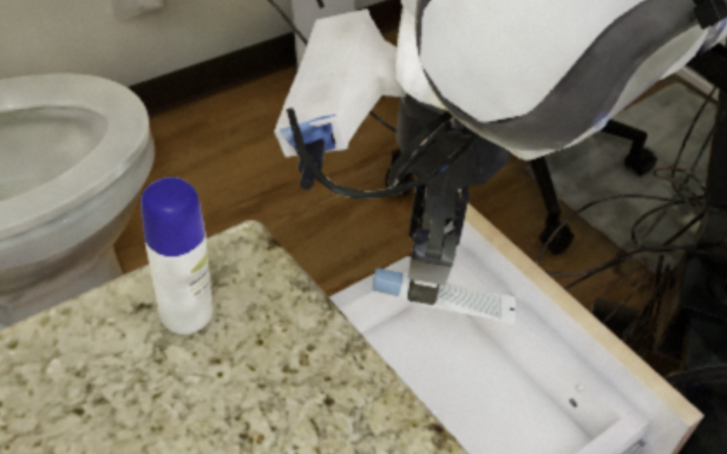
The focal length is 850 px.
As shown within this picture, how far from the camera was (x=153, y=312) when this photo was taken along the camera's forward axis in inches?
24.09

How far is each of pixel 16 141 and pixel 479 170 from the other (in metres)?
1.182

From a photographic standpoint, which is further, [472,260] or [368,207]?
[368,207]

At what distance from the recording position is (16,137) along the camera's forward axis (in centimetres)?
148.4

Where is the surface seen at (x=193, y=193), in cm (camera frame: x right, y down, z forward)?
(-10.4, -2.1, 52.7)

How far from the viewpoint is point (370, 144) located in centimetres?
203.3

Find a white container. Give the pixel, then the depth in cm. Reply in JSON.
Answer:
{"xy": [176, 279], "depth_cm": 55.5}

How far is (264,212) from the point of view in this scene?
1851 millimetres

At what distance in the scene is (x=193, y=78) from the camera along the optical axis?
6.745ft

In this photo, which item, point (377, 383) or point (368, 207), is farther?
point (368, 207)

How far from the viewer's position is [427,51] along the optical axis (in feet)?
1.143

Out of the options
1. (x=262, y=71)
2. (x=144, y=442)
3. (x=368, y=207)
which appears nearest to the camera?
(x=144, y=442)

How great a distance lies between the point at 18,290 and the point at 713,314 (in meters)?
1.019

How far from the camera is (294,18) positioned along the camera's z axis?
6.832 ft

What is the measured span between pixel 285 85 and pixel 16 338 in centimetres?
163.7

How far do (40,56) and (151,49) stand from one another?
0.816 ft

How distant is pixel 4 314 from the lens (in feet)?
4.670

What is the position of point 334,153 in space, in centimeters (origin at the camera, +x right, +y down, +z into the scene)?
(-6.8, -17.3, 200.1)

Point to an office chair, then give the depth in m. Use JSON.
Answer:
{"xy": [637, 153], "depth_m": 2.009}
